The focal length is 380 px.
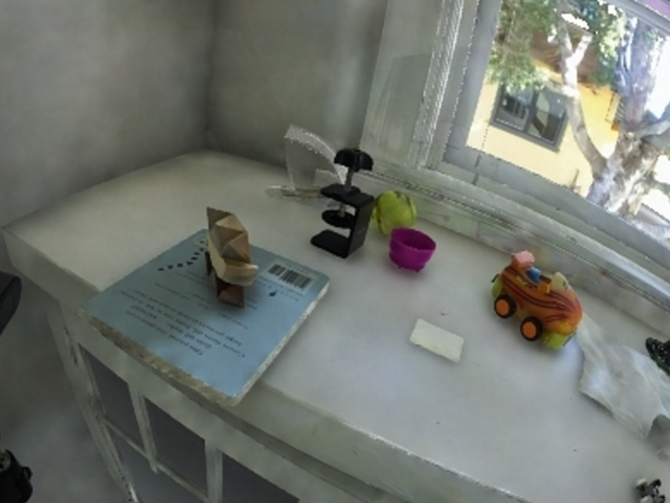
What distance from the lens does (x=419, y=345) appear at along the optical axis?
339 millimetres

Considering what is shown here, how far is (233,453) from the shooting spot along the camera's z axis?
0.363 metres

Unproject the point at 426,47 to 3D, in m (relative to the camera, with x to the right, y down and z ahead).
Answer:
(0.146, -0.311, 0.518)

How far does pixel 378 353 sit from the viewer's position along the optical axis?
12.61 inches

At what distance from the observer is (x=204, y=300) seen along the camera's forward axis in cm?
30.6

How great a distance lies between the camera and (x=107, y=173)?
0.527 m

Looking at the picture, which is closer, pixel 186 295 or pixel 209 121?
pixel 186 295

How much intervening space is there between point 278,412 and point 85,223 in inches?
13.57

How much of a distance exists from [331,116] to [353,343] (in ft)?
1.447

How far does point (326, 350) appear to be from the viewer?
0.310 metres

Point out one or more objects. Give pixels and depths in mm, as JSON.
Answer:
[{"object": "white crumpled sheet", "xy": [641, 383], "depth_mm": 335}, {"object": "black clamp", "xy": [329, 242], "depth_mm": 469}, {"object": "orange toy car", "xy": [517, 283], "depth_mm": 412}, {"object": "off-white rectangular slab", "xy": [424, 336], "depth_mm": 352}, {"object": "wooden block", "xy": [224, 224], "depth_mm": 292}, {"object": "light blue board book", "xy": [138, 319], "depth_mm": 268}]

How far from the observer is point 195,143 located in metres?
0.717

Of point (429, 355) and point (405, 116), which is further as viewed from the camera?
point (405, 116)

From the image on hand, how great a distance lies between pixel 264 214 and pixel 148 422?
344mm

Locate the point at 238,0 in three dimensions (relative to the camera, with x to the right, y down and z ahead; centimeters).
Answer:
(-15.9, -47.6, 59.7)

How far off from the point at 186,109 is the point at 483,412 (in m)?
0.681

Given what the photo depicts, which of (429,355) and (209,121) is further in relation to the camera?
(209,121)

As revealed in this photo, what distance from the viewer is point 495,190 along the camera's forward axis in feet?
2.018
